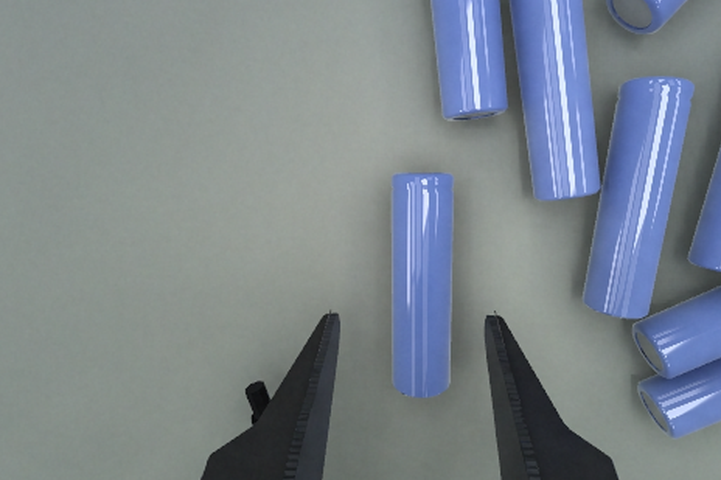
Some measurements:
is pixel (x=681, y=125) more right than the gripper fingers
yes
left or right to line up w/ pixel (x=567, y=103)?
Right, no doubt.
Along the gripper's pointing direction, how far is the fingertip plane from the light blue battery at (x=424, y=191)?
3.1 centimeters more.
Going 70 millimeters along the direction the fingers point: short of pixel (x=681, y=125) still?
no
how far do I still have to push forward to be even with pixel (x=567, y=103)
4.1 centimeters.
